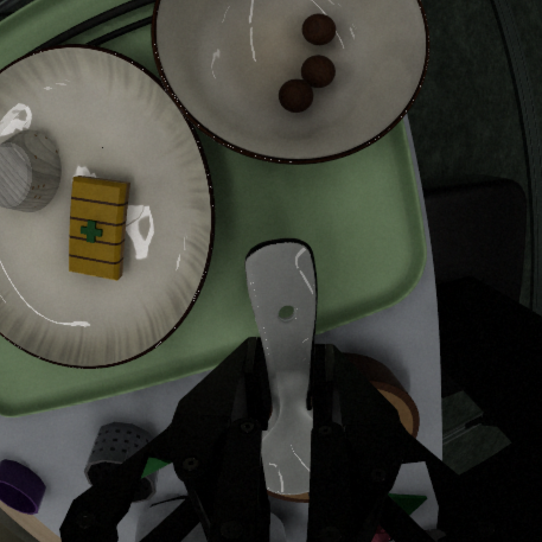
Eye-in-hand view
Prompt: what's the in-plane offset to the yellow striped block at <107, 196> from the tool tip's line
Response: 0.096 metres to the left and 0.055 metres up should do it.

Prompt: For a straight-on approach to the purple container, what lateral and vertical repositioning does the gripper need first?
Response: Just 0.269 metres to the left and 0.194 metres down.

Prompt: I need the offset from my fingertips to the grey tapered cylinder along my own left/right, up/down and forward/back axes.
Response: Move the gripper 0.136 metres to the left, 0.083 metres up and 0.047 metres forward.

Prompt: What forward advance puts the fingertips level with the purple container?
Response: Roughly 0.027 metres ahead of the tips.

Prompt: Robot self-check: advance 0.03 metres in gripper direction; still short of the yellow striped block at <107, 196>? Answer yes or no.
Response: yes

